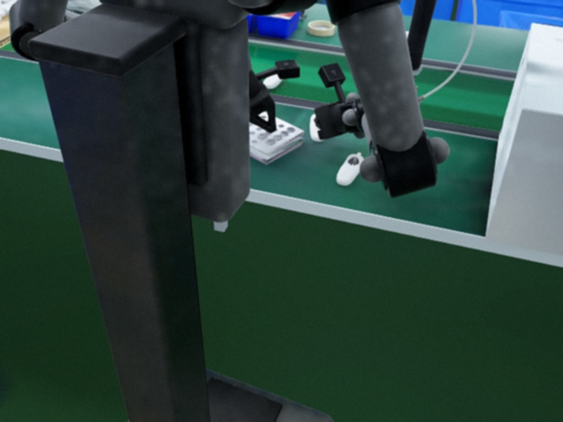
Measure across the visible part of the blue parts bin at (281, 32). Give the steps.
Physical size ≈ 13.0 cm
Opposite edges: (257, 27), (298, 24)
Size in pixels = √((298 − 257)² + (27 − 24)²) = 41 px
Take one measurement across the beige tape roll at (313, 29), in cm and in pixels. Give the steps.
Physical size ≈ 8.3 cm
Opposite edges: (307, 28), (335, 28)
Size in pixels = 335 − 307 = 28 px
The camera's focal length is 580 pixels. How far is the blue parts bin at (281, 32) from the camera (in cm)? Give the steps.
Distance from the camera = focal length × physical size ÷ size in pixels = 580 × 13.0 ÷ 41 = 183.9 cm
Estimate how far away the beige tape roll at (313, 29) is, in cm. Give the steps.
Distance from the camera = focal length × physical size ÷ size in pixels = 580 × 8.3 ÷ 28 = 171.9 cm
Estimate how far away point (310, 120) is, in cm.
132.2
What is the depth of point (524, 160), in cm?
90.8
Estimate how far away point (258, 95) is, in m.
1.122
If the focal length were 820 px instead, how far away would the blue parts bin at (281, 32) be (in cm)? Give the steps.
Distance from the camera = focal length × physical size ÷ size in pixels = 820 × 13.0 ÷ 41 = 260.0 cm
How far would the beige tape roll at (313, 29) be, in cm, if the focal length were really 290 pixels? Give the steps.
Distance from the camera = focal length × physical size ÷ size in pixels = 290 × 8.3 ÷ 28 = 86.0 cm
